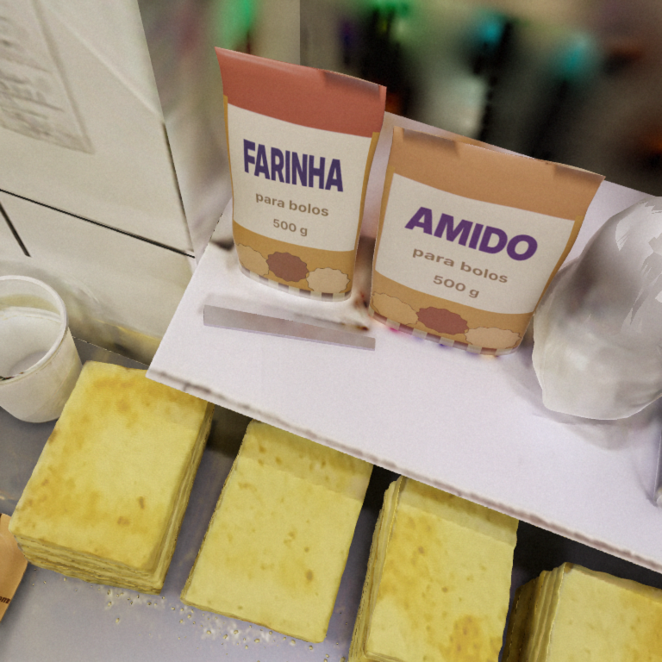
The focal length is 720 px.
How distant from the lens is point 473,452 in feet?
1.630

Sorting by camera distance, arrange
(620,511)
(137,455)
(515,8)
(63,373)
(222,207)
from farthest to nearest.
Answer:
(63,373) → (137,455) → (222,207) → (515,8) → (620,511)

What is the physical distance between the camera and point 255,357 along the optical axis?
528mm

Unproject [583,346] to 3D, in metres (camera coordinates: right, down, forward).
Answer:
(0.155, 0.009, 0.440)

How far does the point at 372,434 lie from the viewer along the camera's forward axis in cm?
50.1

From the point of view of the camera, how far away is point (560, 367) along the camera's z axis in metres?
0.459

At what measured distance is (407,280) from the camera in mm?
497

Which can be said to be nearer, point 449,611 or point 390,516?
point 449,611

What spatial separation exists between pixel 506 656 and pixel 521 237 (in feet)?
1.331

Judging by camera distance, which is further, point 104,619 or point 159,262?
point 104,619

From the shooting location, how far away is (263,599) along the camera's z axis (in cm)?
63.5

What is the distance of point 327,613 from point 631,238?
0.413 metres

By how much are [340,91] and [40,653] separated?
556 millimetres

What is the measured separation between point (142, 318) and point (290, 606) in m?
0.306

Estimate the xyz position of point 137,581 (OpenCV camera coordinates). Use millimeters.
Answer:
(-170, 220, 631)

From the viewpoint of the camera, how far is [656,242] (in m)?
0.390

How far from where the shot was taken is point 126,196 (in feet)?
1.749

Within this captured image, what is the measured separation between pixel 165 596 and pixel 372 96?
499 millimetres

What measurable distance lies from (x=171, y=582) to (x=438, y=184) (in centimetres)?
46.3

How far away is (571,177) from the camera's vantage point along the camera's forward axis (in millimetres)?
407

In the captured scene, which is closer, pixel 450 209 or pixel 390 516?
pixel 450 209

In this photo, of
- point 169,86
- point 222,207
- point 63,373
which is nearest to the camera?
point 169,86

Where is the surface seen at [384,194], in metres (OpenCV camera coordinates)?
(0.034, -0.087, 0.455)
